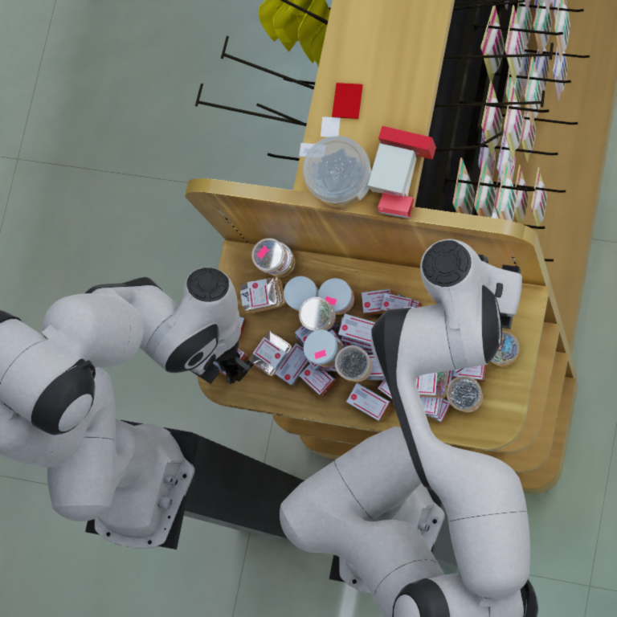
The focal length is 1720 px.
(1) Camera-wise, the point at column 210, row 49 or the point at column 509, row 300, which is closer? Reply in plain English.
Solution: The point at column 509, row 300 is in front.
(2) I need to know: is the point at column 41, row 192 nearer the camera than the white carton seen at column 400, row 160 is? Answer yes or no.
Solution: no
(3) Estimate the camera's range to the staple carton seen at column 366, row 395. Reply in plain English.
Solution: About 304cm from the camera.
